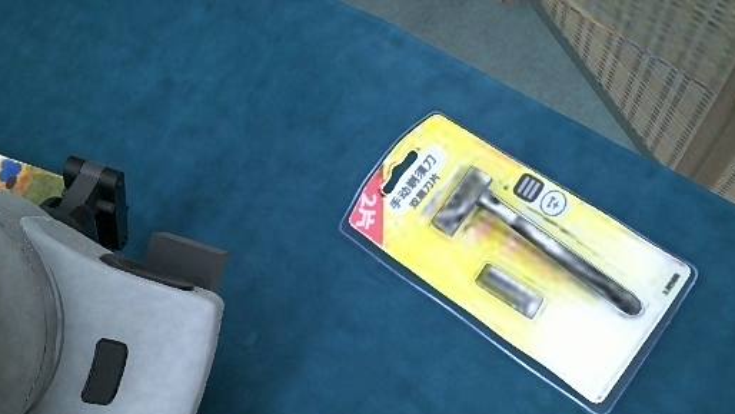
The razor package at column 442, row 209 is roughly 10.4 cm across.
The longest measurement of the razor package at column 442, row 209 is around 19.8 cm.
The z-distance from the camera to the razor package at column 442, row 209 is 40.8 cm.
